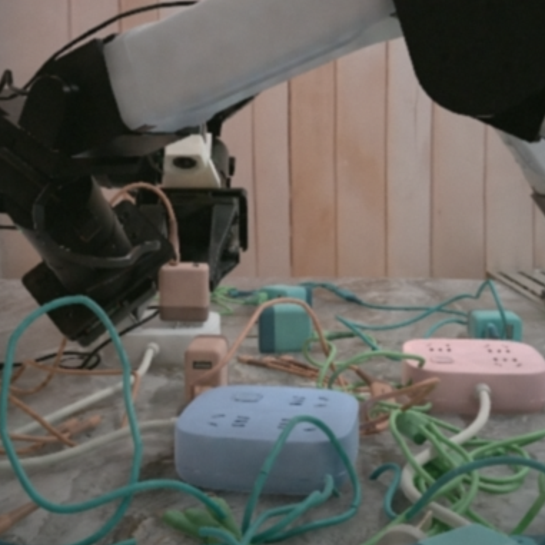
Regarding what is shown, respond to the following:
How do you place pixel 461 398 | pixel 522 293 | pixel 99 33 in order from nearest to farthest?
pixel 461 398
pixel 522 293
pixel 99 33

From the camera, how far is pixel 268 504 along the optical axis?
42.9cm

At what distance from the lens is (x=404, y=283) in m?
1.098

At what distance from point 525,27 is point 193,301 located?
1.342 feet

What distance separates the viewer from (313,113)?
120.0cm

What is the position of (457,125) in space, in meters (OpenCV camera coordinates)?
(0.264, -0.211, 1.197)

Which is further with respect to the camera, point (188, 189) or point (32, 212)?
point (188, 189)

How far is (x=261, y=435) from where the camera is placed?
0.441m

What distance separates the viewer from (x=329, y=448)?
0.433m

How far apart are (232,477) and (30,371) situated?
0.975 ft

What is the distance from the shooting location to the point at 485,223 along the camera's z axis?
1.211m

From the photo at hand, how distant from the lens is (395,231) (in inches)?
47.83

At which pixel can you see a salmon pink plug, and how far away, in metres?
(185,288), 0.693 metres

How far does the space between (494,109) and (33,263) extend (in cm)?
97.3

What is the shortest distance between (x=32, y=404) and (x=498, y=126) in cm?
38.3

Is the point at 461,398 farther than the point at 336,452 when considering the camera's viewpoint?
Yes

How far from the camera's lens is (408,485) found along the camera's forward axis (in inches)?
16.37

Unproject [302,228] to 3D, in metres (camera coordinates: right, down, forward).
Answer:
(0.044, -0.065, 1.218)
